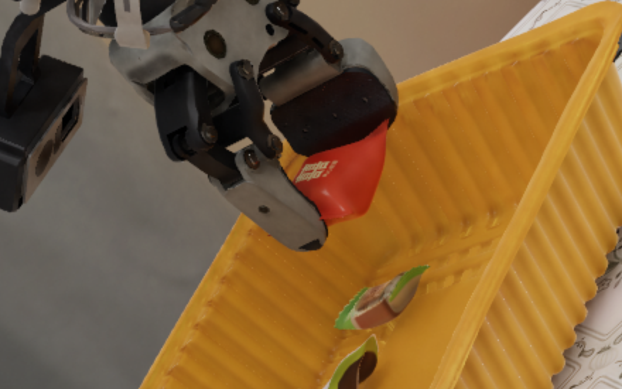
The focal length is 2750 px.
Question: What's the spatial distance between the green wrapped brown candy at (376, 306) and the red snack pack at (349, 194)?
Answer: 7.4 cm

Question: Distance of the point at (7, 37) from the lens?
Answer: 114.0 cm

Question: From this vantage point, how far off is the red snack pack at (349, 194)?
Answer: 115.2 cm

